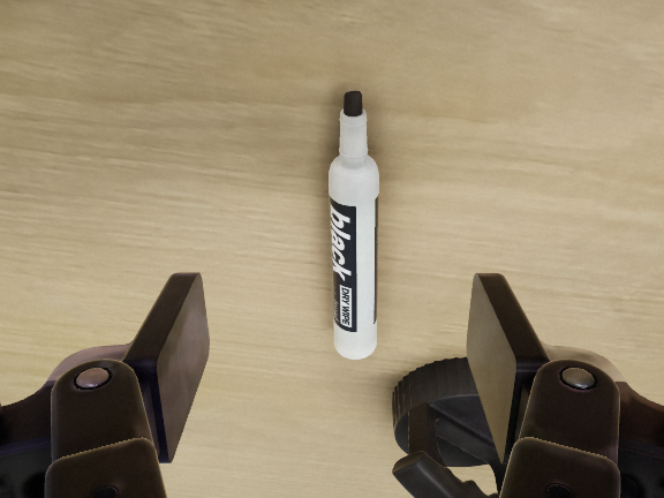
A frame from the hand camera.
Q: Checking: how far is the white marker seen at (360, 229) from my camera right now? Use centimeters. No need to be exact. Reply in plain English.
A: Roughly 20cm from the viewpoint.
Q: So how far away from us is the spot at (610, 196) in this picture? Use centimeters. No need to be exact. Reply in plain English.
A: The depth is 21cm.
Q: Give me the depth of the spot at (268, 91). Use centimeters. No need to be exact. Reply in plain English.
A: The depth is 18cm.
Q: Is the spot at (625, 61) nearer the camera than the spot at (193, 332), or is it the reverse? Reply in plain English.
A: The spot at (193, 332) is closest.
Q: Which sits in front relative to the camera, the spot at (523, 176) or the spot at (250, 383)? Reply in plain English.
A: That would be the spot at (523, 176).
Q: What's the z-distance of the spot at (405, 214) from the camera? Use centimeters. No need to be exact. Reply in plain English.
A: Its depth is about 21cm.
